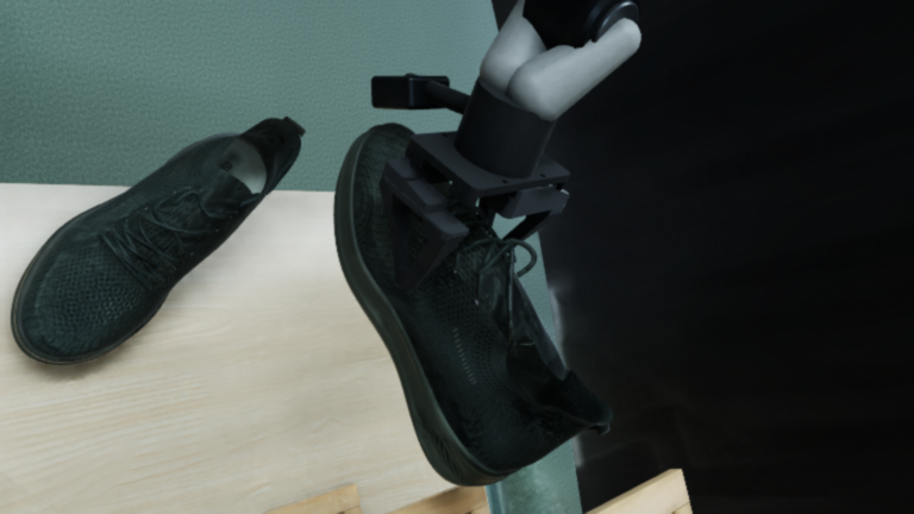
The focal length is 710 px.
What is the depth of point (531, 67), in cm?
42.1
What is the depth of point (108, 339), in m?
0.559
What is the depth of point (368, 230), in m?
0.500
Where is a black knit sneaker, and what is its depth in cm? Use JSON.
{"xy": [50, 323], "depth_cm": 52.6}
